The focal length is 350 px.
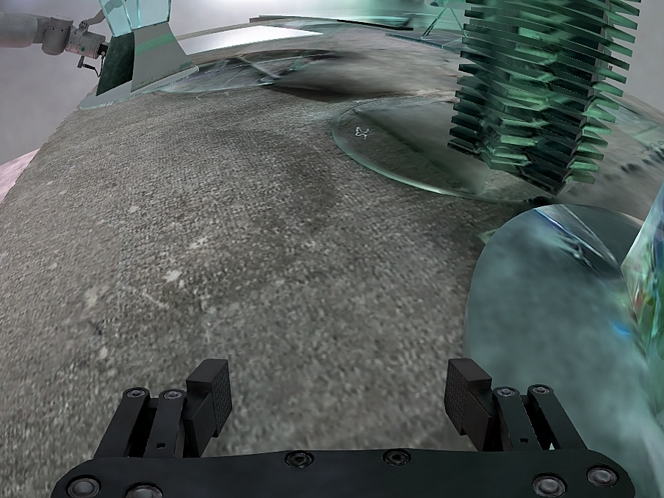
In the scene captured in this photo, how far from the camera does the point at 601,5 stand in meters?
0.129

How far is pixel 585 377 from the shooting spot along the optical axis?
0.093 m

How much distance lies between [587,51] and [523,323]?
0.177 metres

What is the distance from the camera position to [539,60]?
0.547 ft

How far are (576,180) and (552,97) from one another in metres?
0.070

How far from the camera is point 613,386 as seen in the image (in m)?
0.088

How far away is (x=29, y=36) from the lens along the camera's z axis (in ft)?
1.420

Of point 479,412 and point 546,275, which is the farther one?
point 546,275

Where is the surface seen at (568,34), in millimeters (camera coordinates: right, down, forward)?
(137, -125, 145)

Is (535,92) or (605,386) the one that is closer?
(605,386)

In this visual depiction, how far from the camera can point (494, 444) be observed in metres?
0.069

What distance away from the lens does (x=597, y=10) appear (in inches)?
4.85

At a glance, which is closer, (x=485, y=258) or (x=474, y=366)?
(x=474, y=366)

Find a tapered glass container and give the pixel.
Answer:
(131,22)

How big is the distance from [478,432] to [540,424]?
1.6 centimetres

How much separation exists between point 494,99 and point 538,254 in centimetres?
11.5

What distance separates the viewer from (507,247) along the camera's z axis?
0.144 meters

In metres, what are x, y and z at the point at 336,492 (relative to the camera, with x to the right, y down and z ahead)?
(0.001, 0.035, 0.042)
